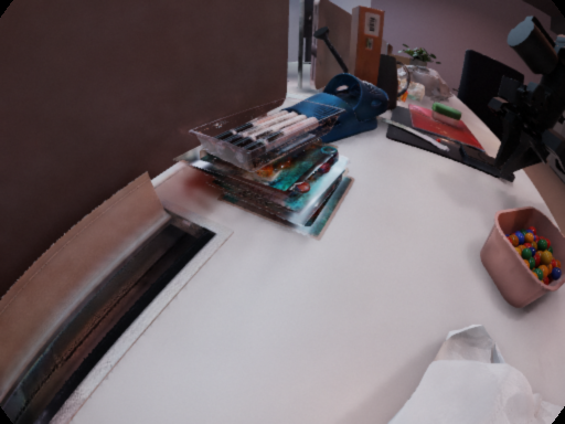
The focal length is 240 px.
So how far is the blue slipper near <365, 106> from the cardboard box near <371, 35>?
About 234 mm
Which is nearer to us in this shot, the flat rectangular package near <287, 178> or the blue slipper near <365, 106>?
The flat rectangular package
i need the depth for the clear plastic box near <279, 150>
About 233 mm
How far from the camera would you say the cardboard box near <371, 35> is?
About 446 mm
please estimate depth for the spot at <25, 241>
About 137 mm
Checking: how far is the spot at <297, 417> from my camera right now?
About 114 mm
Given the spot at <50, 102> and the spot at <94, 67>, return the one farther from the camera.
The spot at <94, 67>
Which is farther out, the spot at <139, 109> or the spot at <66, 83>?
The spot at <139, 109>
